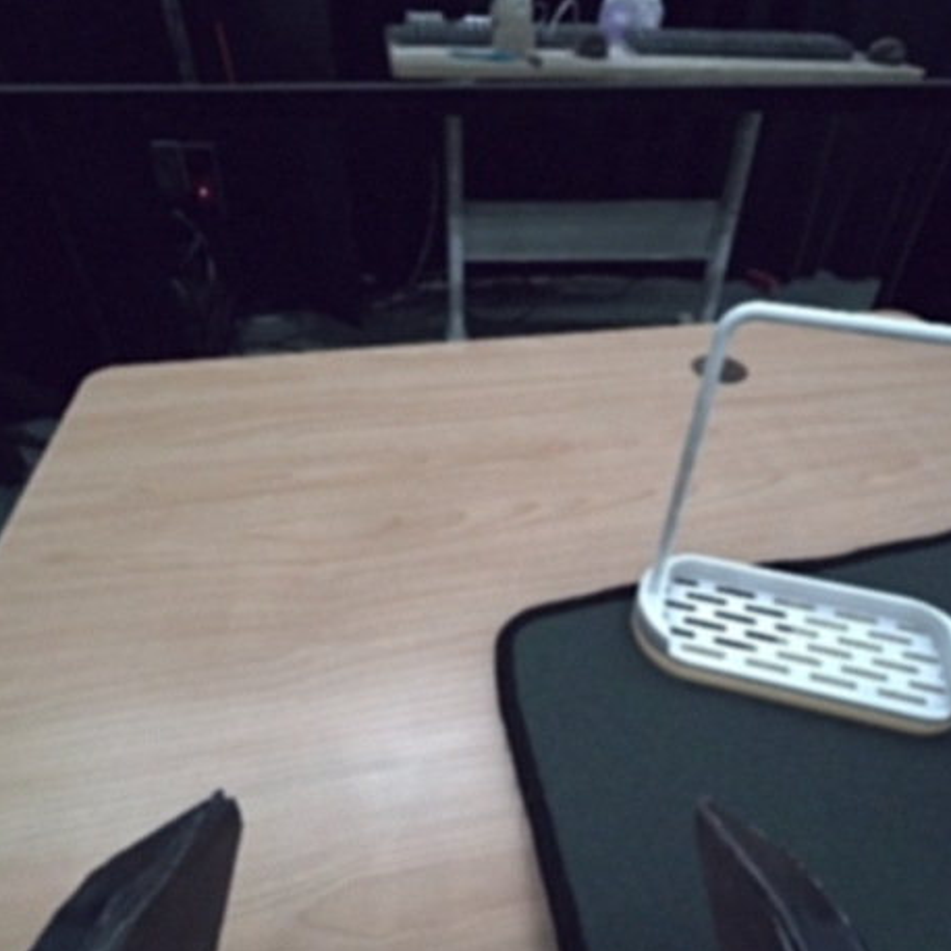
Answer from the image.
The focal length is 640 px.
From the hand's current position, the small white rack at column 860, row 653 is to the right.
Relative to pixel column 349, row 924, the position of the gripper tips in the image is higher.
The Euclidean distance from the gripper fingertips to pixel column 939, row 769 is 292 mm.
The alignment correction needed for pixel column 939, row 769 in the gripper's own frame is 211 mm to the right and 136 mm down.
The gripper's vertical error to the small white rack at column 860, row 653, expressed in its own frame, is 105 mm down.
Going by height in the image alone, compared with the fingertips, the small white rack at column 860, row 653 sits higher.
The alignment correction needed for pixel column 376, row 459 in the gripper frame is 79 mm to the left and 56 mm down.
